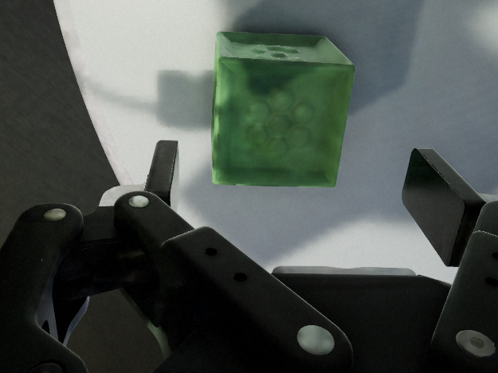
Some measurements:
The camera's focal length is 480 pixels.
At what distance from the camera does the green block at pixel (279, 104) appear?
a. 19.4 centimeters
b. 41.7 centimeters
a

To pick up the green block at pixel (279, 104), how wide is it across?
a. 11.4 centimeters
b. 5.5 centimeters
b

